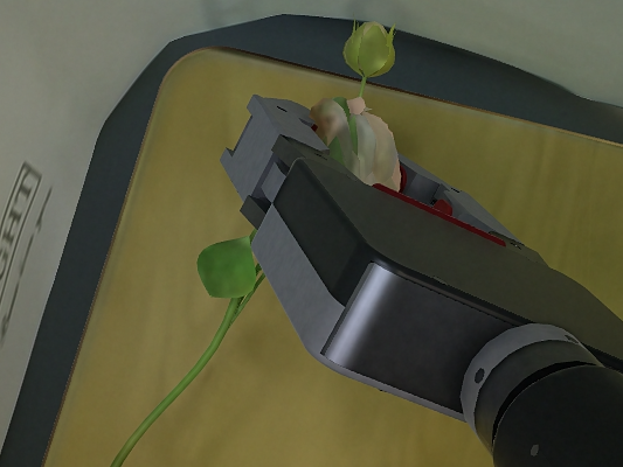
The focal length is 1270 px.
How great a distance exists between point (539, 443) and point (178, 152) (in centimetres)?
45.4

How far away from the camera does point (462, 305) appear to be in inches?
15.93

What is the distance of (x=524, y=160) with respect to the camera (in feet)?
2.53

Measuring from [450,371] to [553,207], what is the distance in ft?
1.22

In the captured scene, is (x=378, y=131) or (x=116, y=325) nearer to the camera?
(x=378, y=131)

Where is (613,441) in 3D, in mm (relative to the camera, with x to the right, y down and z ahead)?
(81, 56, 340)

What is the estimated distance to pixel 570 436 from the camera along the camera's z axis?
350 millimetres

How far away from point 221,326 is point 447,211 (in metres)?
0.13

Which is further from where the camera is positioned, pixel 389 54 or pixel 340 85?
pixel 340 85

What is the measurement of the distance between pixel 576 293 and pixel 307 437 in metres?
0.27

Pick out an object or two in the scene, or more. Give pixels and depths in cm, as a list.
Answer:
- peony spray (371, 150): 60.1 cm

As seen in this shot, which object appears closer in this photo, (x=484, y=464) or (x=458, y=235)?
(x=458, y=235)

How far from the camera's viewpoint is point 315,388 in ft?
2.44

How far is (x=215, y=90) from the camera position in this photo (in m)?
0.78

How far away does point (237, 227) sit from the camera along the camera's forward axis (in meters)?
0.76

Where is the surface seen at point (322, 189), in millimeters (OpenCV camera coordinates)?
(4, -16, 450)

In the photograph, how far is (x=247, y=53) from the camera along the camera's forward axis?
787mm

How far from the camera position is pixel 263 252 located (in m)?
0.47
